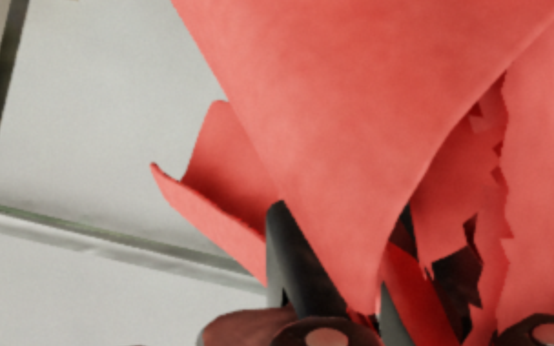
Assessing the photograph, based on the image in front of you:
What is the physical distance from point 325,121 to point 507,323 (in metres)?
0.030

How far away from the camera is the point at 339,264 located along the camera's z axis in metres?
0.114

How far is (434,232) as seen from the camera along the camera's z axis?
118mm

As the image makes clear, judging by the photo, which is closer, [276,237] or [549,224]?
[549,224]

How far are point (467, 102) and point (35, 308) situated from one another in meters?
2.034

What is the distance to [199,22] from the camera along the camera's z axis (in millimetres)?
137

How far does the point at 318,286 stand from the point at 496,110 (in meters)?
0.028

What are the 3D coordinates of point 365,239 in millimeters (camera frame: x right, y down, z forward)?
(8, 6, 111)

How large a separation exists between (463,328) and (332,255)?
0.029 metres

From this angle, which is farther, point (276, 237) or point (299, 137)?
point (276, 237)

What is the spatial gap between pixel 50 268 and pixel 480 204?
6.729 ft

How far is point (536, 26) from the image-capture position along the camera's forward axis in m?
0.124

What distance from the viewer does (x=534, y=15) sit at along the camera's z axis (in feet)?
0.409

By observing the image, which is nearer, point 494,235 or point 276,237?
point 494,235

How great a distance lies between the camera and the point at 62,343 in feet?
6.845

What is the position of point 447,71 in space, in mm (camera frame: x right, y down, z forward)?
(15, -9, 118)

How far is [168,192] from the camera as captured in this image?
0.292 meters

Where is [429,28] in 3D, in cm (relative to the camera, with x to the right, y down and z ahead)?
(1.4, -1.4, 12.2)

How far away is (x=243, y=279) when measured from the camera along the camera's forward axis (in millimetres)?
2159

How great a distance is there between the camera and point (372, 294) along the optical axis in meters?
0.112
